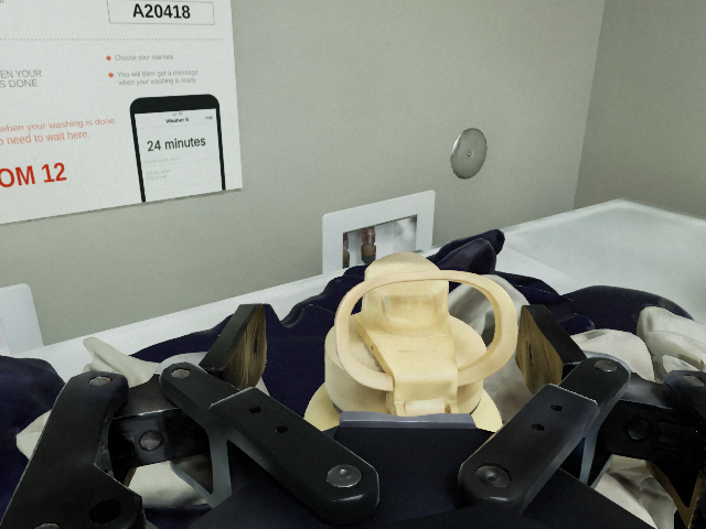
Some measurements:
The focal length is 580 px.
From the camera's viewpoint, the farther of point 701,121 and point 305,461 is point 701,121.
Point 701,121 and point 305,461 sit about 1368 mm from each other.
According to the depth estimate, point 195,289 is 933 mm from the camera.
